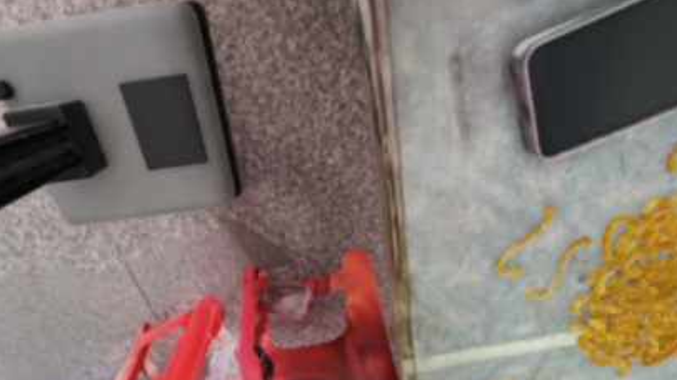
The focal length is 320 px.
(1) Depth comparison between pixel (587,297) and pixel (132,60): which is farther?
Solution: Pixel (132,60)
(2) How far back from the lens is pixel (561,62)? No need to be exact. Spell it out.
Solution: Twenty-two centimetres
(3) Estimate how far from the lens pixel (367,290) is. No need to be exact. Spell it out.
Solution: Ninety-nine centimetres
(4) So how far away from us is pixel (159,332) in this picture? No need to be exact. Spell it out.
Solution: One hundred centimetres
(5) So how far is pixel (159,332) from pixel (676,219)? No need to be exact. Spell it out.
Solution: One hundred twenty-five centimetres
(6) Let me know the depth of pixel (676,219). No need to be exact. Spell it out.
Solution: Twenty-eight centimetres
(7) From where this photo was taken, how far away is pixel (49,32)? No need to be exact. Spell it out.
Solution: Fifty-seven centimetres
